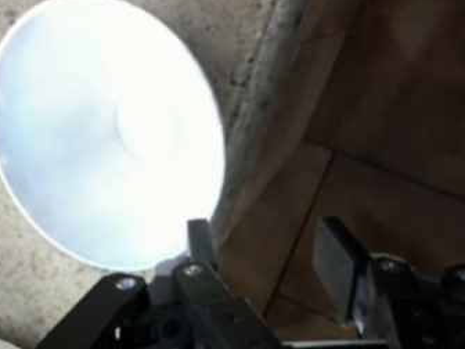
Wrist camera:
Query: L/R offset to the white bowl at x=76, y=159 from the tips?
Result: The horizontal offset in the image from the tool tip to the white bowl at x=76, y=159 is 8.8 cm left.
Query: Could you tell me the side and height adjustment to line the gripper up with the surface at x=234, y=38?
Result: In its own frame, the gripper should go toward the surface at x=234, y=38 by 0.1 cm left and 6.7 cm up.
Query: Up or down, and how much, to bring the fingers in line with the white bowl at x=76, y=159 in the wrist camera picture?
Result: The tool-frame vertical offset from the gripper line to the white bowl at x=76, y=159 comes out to 0.3 cm up.
Query: What's the depth of the white bowl at x=76, y=159 in this frame?
Result: The camera sees the white bowl at x=76, y=159 at a depth of 26.2 cm.
Query: Compute the distance along the gripper's forward axis from the finger tips to the surface at x=234, y=38.
Result: Measured along the approach axis, the fingertips are short of the surface at x=234, y=38 by 9.2 cm.
